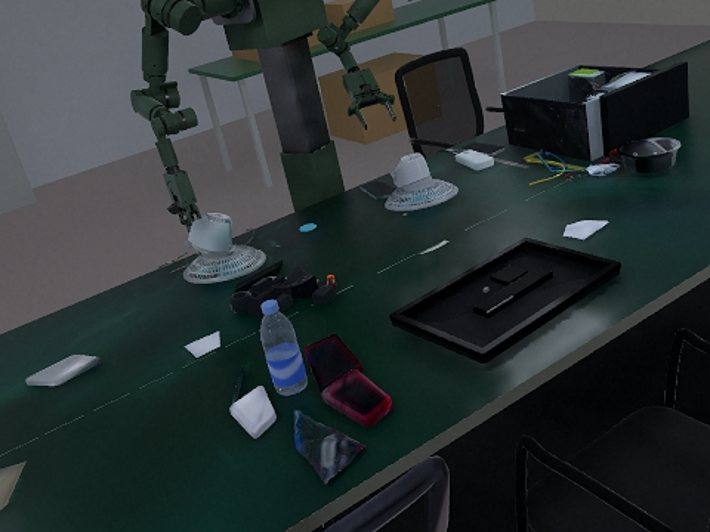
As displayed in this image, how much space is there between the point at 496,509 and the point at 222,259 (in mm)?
1033

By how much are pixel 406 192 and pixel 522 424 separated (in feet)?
2.77

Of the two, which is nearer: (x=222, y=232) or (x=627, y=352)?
(x=222, y=232)

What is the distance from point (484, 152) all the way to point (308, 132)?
59.3cm

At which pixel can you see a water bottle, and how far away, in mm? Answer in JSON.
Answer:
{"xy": [287, 348], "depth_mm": 1592}

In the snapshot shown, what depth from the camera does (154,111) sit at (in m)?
2.33

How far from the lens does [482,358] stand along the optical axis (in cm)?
155.3

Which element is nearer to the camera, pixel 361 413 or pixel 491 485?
pixel 361 413

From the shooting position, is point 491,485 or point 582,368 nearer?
point 491,485

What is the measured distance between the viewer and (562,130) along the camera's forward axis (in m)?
2.52

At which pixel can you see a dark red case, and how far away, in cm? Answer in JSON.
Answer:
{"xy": [360, 405], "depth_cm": 151.9}

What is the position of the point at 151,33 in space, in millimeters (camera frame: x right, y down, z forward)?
(-581, -667, 2359)

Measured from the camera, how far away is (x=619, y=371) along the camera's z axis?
8.950ft

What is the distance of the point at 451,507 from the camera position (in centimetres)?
231.8

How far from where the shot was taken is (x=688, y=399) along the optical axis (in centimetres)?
251.8

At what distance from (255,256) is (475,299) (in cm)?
68.7

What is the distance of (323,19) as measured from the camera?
8.776 ft

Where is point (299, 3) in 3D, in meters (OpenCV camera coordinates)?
(-0.175, -0.830, 2.580)

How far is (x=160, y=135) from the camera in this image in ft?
7.39

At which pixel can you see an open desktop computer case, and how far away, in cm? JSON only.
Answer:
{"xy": [545, 116], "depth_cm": 256.5}

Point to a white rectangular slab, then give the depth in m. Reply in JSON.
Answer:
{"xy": [256, 407], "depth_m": 1.594}
